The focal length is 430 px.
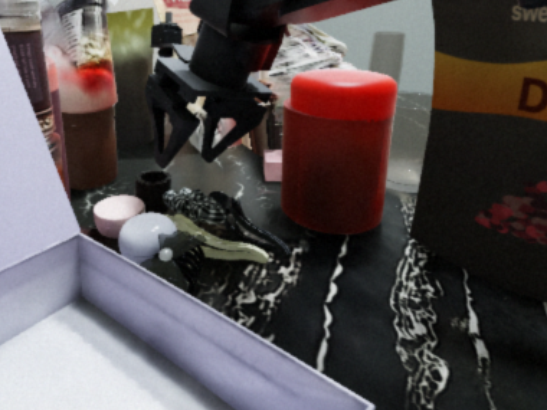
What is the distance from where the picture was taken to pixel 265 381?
251mm

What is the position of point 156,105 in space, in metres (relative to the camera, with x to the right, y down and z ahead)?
(-0.117, -0.097, 0.382)

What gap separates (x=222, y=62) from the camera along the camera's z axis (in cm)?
35.5

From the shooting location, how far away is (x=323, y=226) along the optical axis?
451mm

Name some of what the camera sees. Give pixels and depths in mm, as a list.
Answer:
- red canister (349, 170): 423 mm
- black white checked scrunchie (213, 215): 406 mm

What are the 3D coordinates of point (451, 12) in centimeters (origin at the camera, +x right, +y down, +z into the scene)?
(12.8, -15.3, 34.2)

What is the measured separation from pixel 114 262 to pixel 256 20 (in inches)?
8.79

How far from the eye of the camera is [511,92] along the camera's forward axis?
0.35 metres

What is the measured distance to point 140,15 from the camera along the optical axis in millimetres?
582

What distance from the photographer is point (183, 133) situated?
1.199 ft

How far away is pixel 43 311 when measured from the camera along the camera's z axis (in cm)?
30.5

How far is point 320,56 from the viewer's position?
1.764 ft

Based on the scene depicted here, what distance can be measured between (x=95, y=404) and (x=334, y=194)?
26.8 cm
